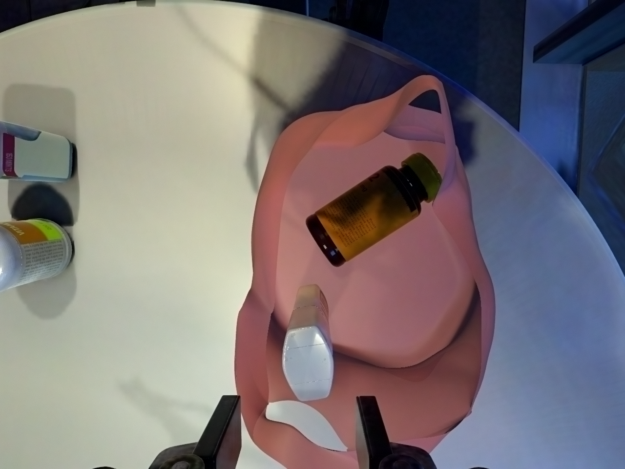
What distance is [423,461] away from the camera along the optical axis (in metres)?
0.109

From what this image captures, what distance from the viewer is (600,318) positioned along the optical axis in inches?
13.55

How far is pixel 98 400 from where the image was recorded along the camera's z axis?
1.179ft

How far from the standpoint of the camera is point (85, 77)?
13.06 inches

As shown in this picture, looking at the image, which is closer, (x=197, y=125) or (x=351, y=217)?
(x=351, y=217)

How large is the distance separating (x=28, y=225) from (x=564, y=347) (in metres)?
0.475

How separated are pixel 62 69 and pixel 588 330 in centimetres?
52.2

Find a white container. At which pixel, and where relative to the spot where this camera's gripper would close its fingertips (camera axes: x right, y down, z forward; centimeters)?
(310, 292), offset (0.4, -2.4, 16.1)

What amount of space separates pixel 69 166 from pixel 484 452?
18.02 inches

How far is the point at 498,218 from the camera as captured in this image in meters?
0.337

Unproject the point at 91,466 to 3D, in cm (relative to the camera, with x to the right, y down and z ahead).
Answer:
(-21.2, 22.3, 36.6)

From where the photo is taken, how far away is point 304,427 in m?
0.358

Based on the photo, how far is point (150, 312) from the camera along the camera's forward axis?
1.150 feet

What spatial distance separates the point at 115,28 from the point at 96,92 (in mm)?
57

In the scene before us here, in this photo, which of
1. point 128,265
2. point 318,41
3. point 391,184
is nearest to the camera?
point 391,184

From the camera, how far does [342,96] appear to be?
1.082ft

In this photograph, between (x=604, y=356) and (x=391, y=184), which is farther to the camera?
(x=604, y=356)

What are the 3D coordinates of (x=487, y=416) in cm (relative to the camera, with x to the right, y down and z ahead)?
(16.3, 17.0, 35.5)

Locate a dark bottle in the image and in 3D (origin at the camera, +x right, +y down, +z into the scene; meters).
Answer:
(342, 226), at (0.023, -0.006, 0.289)
